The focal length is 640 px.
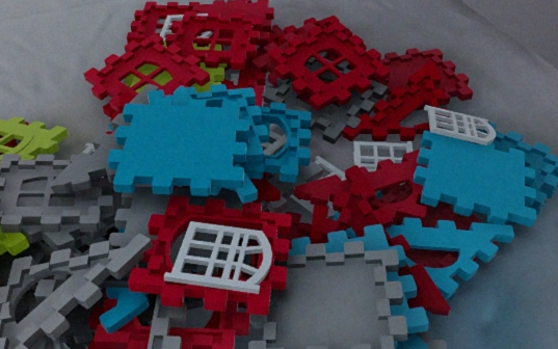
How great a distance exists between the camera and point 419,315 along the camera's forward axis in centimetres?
21.9

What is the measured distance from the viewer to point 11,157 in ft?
0.932

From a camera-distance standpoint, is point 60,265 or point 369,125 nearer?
point 60,265

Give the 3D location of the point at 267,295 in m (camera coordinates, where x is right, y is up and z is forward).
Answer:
(-0.004, -0.041, 0.214)

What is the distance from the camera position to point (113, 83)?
34.4cm

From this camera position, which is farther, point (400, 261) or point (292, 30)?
point (292, 30)

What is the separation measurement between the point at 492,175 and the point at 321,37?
132 millimetres

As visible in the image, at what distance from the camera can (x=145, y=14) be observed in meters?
0.426

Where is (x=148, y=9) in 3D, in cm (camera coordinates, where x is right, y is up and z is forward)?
(-8.6, 10.8, 42.5)

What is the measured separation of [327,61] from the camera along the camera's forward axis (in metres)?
0.356

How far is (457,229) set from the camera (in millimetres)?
274

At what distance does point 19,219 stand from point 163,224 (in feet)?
0.189

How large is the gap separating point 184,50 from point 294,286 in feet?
0.611

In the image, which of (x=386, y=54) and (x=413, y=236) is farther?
(x=386, y=54)

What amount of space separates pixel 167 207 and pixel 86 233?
0.037 m

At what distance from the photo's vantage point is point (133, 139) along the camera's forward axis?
25.7 centimetres

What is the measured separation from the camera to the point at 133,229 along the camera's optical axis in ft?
0.797
